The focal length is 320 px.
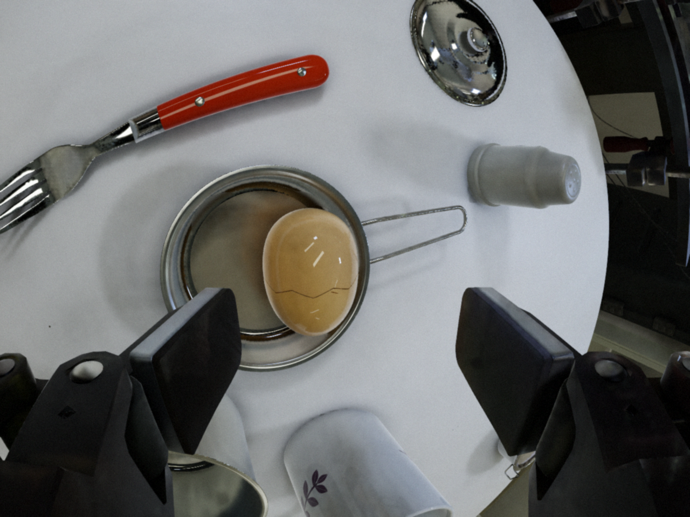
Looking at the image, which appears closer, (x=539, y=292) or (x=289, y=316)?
(x=289, y=316)

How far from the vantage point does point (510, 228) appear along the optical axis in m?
0.233

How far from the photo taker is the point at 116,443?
24mm

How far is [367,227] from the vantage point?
0.597ft

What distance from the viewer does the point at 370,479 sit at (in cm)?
14.4

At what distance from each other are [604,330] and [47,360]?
180.2 centimetres

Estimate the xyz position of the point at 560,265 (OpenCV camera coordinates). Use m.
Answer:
(0.228, 0.008, 0.282)

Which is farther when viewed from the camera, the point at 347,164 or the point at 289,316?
the point at 347,164

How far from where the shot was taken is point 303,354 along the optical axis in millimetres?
156

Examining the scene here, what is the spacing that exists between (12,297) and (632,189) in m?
1.950

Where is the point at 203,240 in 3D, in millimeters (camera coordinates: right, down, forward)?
(-70, -9, 147)

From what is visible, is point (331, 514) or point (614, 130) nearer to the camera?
point (331, 514)

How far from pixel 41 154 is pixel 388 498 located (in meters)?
0.250

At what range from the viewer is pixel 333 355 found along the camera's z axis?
0.193 m

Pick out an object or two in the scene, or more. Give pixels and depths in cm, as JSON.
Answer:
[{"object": "brown egg", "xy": [319, 321], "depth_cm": 13.6}, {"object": "steel lid", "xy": [474, 64], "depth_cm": 17.5}, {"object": "red handled fork", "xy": [62, 172], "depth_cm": 10.6}]

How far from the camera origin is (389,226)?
0.187m

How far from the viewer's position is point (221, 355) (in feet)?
0.209

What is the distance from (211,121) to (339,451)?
7.72 inches
